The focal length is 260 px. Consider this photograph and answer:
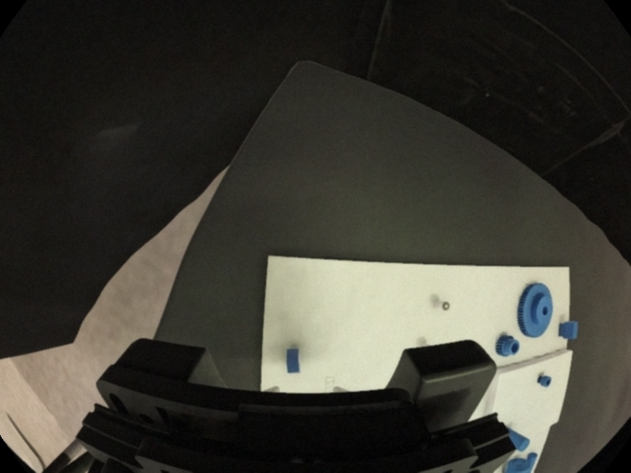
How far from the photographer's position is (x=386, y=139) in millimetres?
252

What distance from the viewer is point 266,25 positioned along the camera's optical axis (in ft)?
1.55

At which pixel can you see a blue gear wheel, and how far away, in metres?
(535,303), 0.199 metres

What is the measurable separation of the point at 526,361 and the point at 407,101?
336mm

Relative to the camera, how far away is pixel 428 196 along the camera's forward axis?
0.24 m

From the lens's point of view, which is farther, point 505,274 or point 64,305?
point 64,305

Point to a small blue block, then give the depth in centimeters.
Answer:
[292,356], 17.9 centimeters

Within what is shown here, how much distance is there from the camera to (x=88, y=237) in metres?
0.64

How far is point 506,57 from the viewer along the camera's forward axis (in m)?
0.38

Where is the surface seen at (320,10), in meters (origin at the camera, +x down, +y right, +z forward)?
(-0.600, 0.012, 0.495)

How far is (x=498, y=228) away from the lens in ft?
0.78

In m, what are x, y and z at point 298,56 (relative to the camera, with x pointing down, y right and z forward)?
(-0.548, -0.051, 0.647)

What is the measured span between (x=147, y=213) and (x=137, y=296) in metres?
0.39

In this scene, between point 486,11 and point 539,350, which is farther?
point 486,11

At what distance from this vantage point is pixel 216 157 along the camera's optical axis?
0.90m

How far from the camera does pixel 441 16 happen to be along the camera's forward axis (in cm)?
36.2

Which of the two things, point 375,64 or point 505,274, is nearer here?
point 505,274

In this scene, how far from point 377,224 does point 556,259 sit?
0.871ft

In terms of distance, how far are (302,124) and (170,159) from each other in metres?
0.62
